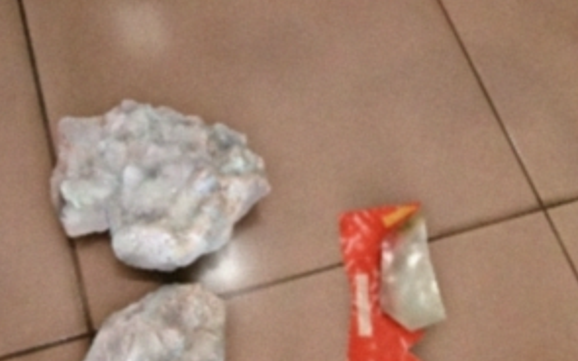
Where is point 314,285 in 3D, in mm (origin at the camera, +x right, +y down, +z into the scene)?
(14, 63, 246)

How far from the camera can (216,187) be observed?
0.222 meters

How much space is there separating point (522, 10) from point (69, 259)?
0.398 m

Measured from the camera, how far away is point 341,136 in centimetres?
29.9

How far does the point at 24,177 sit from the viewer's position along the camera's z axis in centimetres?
24.1

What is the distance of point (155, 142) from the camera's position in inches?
8.83

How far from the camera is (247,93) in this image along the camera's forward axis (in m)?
0.299

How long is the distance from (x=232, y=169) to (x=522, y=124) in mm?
235

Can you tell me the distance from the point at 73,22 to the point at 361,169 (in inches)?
7.96

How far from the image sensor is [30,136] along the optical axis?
253 millimetres

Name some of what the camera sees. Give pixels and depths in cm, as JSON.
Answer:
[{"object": "red wrapper", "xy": [379, 330], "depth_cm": 23.4}, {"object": "crumpled paper", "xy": [165, 159], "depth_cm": 21.4}]

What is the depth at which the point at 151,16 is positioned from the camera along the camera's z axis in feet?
1.017

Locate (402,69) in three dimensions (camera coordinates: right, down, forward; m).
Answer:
(0.082, -0.075, 0.338)

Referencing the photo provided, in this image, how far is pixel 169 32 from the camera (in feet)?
1.008
